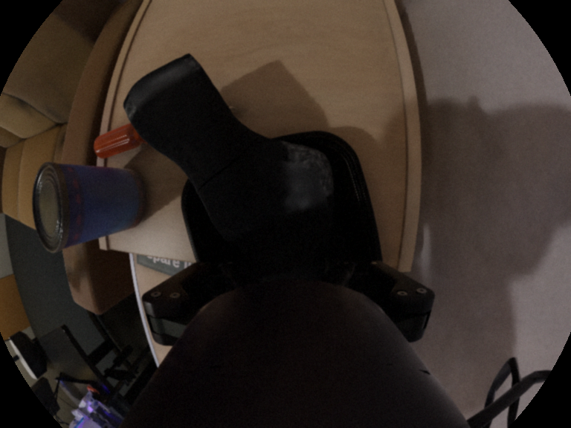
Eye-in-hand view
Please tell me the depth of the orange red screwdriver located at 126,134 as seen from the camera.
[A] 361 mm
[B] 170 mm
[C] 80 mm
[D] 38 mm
[B]
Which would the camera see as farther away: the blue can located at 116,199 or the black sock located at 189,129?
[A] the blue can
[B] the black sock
[A]
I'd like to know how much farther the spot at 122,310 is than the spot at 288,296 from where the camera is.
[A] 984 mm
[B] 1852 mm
[A]
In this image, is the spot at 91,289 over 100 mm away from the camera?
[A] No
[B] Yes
[B]
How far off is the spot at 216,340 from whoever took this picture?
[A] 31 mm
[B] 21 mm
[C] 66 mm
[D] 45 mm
[A]
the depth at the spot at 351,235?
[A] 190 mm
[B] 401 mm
[A]
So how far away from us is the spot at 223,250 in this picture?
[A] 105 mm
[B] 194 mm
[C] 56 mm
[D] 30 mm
[B]
